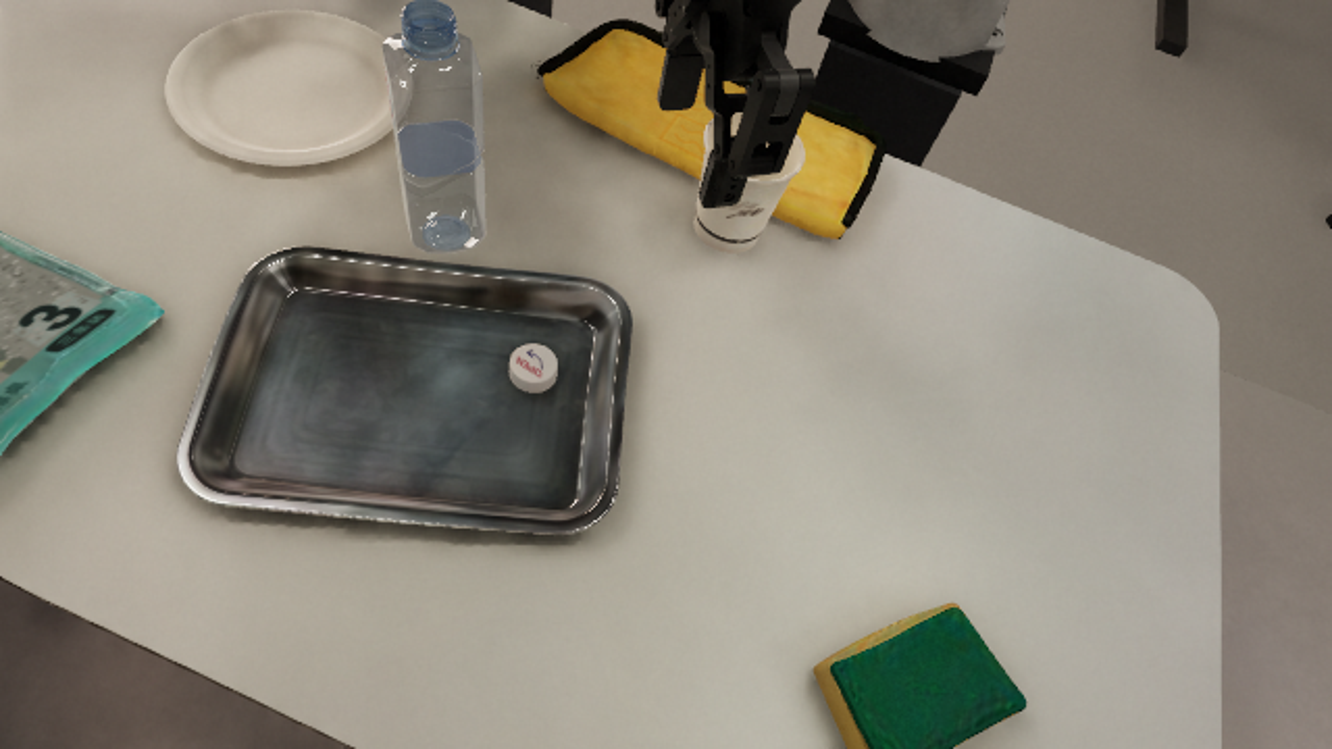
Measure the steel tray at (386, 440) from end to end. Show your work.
Physical size ≈ 25.6 cm
Edges: (204, 370), (624, 410)
Size in the image = √((624 - 204)² + (410 - 370)²) = 422 px
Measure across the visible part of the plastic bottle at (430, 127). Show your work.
Physical size ≈ 5.4 cm
Edges: (393, 132), (482, 120)
Size in the image = √((482 - 393)² + (132 - 120)²) = 90 px
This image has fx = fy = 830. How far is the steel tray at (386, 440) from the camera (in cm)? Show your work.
Depth = focal length · physical size / size in the image = 830 · 25.6 / 422 = 50.4 cm
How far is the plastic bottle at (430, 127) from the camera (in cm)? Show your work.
Depth = focal length · physical size / size in the image = 830 · 5.4 / 90 = 49.8 cm
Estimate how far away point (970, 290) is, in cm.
67.0
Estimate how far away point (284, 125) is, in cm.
63.8
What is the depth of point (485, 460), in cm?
51.8
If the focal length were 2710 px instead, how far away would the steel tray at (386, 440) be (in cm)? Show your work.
Depth = focal length · physical size / size in the image = 2710 · 25.6 / 422 = 164.4 cm
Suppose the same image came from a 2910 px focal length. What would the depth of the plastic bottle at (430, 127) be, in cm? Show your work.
Depth = focal length · physical size / size in the image = 2910 · 5.4 / 90 = 174.6 cm
